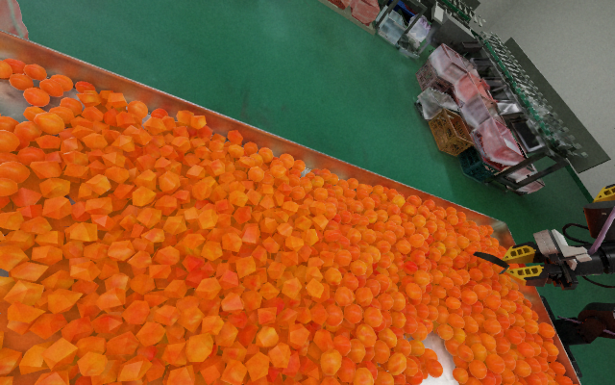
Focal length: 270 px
[INFO] camera depth of the flat strip at (493, 258): 0.548 meters.
[INFO] camera depth of the spot at (510, 320): 0.595 meters.
[INFO] camera depth of the spot at (192, 266): 0.345 meters.
[INFO] camera depth of the spot at (20, 384): 0.262 meters.
